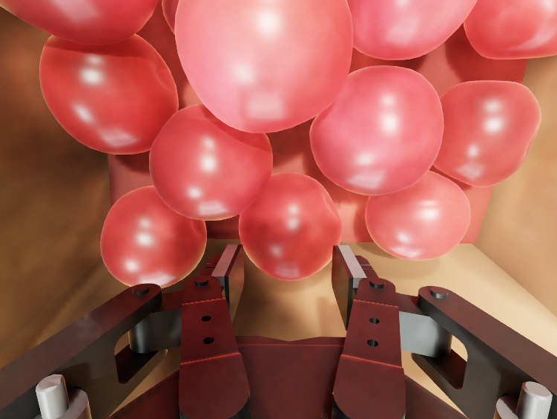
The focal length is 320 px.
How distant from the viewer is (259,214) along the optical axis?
0.575 feet

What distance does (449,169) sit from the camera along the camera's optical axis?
0.179 metres

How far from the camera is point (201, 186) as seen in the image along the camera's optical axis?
0.158m

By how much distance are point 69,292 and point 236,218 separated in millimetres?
114

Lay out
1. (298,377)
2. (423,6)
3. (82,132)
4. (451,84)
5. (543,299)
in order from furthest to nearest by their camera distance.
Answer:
1. (451,84)
2. (543,299)
3. (82,132)
4. (423,6)
5. (298,377)

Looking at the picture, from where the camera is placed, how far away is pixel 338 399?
0.178ft

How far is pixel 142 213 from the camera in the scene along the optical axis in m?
0.177

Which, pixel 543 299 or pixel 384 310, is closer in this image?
pixel 384 310

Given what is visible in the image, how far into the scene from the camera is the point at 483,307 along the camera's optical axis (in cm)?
17.6

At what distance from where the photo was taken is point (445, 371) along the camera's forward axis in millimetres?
97

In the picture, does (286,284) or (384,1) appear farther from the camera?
(286,284)

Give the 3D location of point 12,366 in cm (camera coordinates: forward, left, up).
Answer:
(7.2, 6.0, -3.5)

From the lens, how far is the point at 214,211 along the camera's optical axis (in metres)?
0.169

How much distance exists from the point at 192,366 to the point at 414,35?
0.153 m

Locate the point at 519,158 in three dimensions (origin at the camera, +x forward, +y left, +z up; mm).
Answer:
(165, -124, 26)

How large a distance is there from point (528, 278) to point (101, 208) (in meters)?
0.276

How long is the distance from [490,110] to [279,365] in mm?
158

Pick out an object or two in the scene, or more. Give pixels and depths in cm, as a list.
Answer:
- tomato [300, 221]: 16.8 cm
